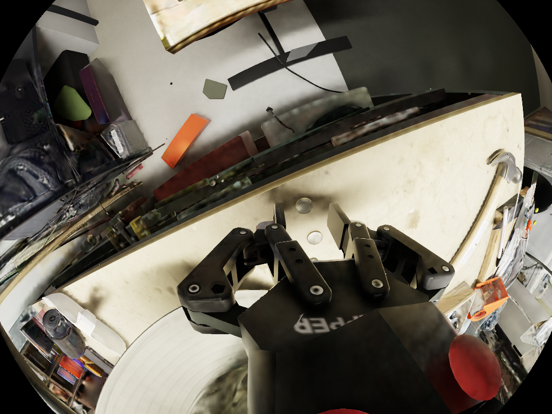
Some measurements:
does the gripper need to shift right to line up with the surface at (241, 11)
no
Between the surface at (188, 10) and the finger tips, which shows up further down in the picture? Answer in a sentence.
In the picture, the finger tips appear further down.
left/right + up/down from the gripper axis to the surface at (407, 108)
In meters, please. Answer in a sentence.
To center the surface at (407, 108) on the tool axis, the gripper moves 0.220 metres to the right and 0.117 metres up.
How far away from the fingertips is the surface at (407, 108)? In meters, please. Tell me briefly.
Approximately 0.309 metres.
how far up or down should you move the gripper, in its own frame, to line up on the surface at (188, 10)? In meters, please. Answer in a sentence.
The TCP, moving up or down in the gripper's frame to center on the surface at (188, 10), needs to go 0.256 metres up.
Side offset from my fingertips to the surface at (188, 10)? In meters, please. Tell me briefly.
Roughly 0.144 metres to the left for the surface at (188, 10).
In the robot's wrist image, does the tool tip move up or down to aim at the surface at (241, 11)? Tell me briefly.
Up in the wrist-cam view.
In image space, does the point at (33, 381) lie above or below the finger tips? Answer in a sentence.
The point at (33, 381) appears below the finger tips in the shot.
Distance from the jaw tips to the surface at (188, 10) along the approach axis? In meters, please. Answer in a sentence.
I'd say 0.134 metres.
